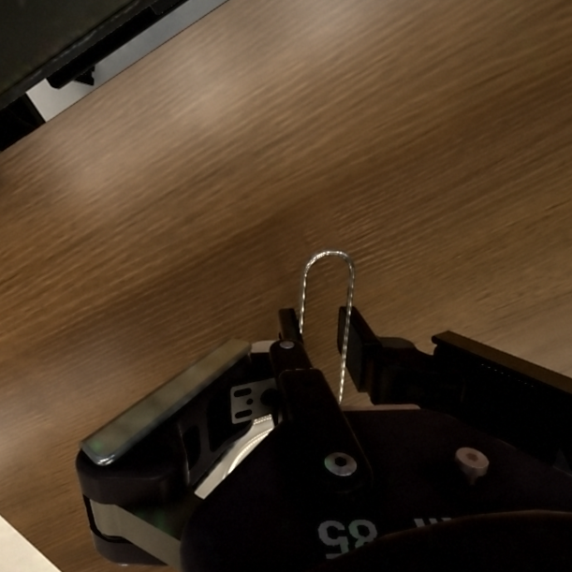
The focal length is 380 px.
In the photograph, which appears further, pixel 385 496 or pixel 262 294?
pixel 262 294

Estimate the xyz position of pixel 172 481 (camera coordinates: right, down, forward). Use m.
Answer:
(-0.023, 0.040, 0.073)

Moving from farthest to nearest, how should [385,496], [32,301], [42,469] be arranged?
1. [42,469]
2. [32,301]
3. [385,496]

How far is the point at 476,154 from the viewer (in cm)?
23.4

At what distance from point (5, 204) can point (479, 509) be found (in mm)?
271

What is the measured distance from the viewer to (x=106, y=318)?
0.248 m

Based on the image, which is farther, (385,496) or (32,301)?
(32,301)

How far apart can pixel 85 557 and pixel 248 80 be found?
40.4 cm

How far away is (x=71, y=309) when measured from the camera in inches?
9.62

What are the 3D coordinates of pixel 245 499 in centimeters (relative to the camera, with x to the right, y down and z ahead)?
(-0.8, 4.0, 6.9)

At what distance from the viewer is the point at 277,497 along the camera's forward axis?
0.228 feet

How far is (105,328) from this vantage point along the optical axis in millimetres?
250

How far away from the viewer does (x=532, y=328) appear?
0.896 ft

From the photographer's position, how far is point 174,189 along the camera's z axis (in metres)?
0.226

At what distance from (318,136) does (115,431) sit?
19.5 centimetres

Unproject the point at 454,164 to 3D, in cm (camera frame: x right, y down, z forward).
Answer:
(9.8, -7.1, 23.5)

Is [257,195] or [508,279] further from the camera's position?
[508,279]

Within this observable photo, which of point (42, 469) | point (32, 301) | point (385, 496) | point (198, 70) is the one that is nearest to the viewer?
point (385, 496)

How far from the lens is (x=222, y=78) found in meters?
0.211

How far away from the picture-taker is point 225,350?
11.5 cm

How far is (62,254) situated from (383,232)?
0.204 m

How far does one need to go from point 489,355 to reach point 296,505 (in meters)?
0.076

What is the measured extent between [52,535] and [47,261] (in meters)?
0.250
